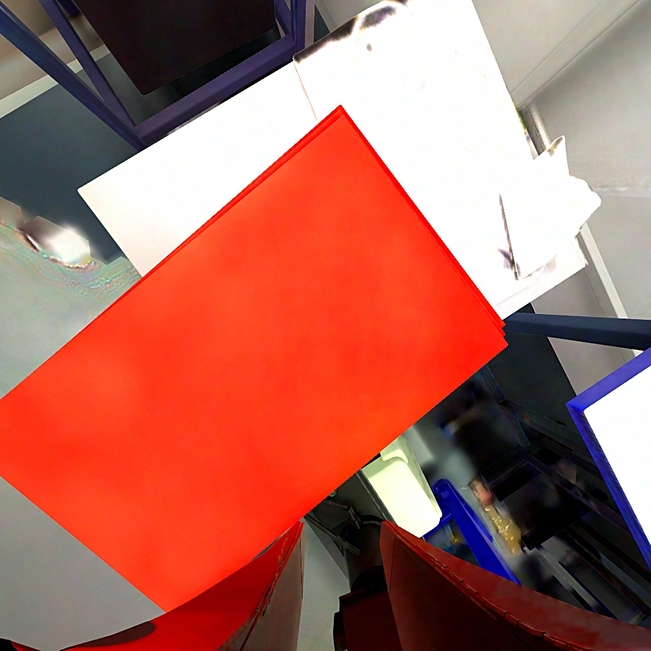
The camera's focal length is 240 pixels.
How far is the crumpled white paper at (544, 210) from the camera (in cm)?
38.7
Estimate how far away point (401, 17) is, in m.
0.334
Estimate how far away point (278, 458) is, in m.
0.200
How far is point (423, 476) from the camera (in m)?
0.841
